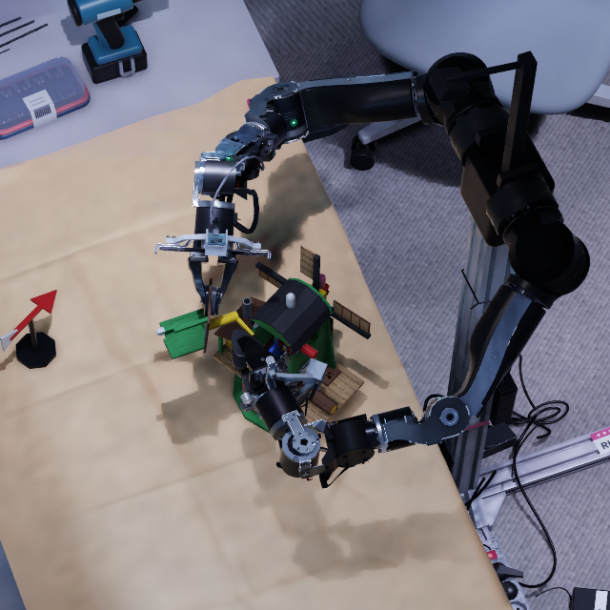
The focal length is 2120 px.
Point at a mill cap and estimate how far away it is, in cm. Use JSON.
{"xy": [283, 321], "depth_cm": 321.2}
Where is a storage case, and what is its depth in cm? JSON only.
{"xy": [19, 111], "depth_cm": 367.5}
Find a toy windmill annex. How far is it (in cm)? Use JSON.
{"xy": [177, 329], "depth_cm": 306.0}
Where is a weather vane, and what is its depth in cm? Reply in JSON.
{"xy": [30, 356], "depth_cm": 343.9}
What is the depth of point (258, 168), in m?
3.156
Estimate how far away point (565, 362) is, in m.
4.286
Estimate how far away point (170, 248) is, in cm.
309.1
